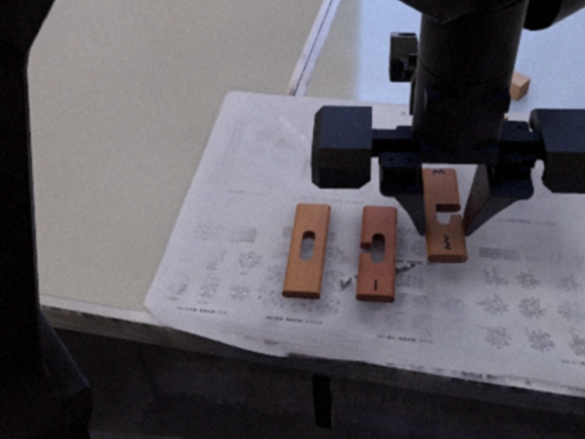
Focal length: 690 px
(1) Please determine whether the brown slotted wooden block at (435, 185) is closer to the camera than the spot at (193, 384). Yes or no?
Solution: Yes.
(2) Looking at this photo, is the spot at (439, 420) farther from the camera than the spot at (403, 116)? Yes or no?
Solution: Yes.
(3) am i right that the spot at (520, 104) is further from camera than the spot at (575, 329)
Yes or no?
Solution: Yes.
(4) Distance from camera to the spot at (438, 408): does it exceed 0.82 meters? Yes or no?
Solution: Yes.
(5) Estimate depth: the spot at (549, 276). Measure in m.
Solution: 0.516 meters.
